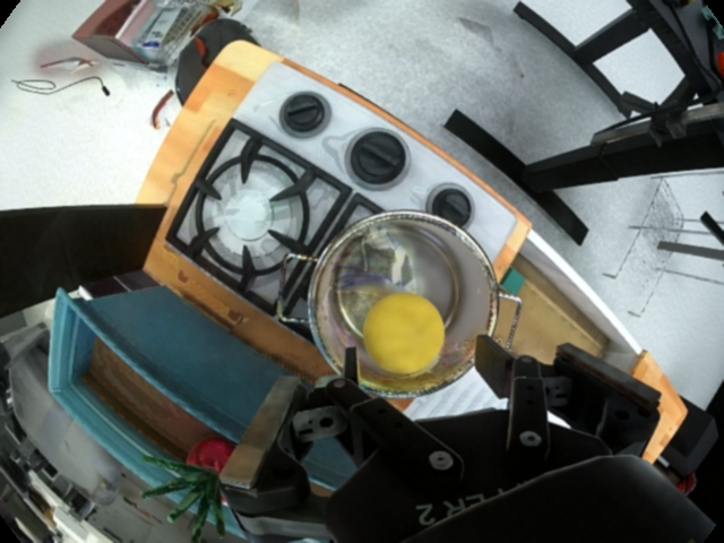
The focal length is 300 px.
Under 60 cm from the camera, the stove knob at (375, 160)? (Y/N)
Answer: Y
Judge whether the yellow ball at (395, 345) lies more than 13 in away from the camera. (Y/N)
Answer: N
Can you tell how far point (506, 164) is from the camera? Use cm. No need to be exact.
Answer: Roughly 78 cm
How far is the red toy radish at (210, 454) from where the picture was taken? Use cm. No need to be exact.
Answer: Roughly 14 cm
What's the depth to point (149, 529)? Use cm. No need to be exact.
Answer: Roughly 83 cm
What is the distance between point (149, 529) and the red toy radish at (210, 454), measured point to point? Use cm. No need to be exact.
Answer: Roughly 168 cm
